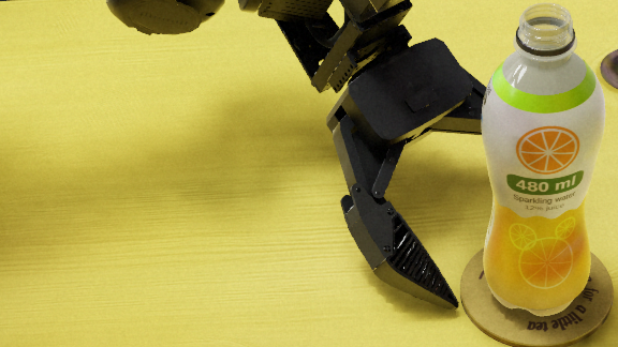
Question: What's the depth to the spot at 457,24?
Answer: Approx. 987 millimetres

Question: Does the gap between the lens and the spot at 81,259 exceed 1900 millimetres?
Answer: No

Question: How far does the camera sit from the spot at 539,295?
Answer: Approx. 722 millimetres

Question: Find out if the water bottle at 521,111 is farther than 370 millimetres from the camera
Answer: Yes

